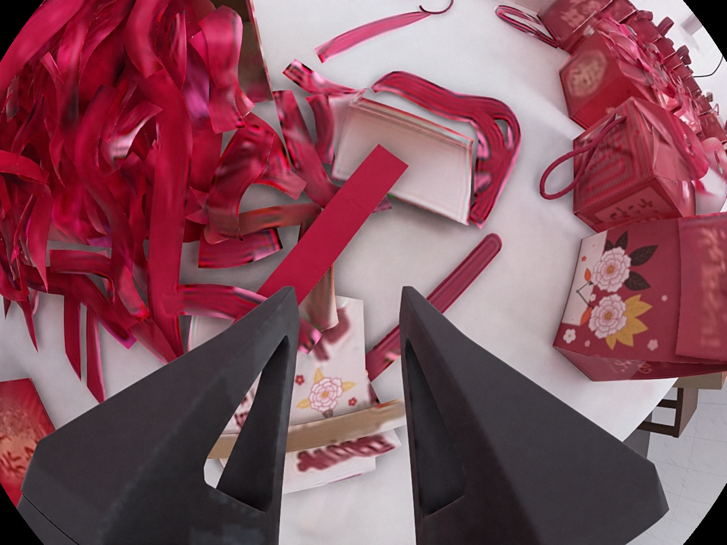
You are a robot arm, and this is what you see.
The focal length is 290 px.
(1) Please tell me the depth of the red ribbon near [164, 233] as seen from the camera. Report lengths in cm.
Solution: Roughly 11.8 cm.
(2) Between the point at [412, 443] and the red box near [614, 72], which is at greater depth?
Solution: I think the red box near [614, 72].
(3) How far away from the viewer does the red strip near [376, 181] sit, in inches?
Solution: Looks like 5.6 in.
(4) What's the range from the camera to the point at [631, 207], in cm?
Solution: Approximately 15.1 cm.
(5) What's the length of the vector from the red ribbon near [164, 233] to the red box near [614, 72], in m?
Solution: ~0.379 m
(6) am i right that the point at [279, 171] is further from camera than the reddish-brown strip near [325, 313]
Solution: Yes.
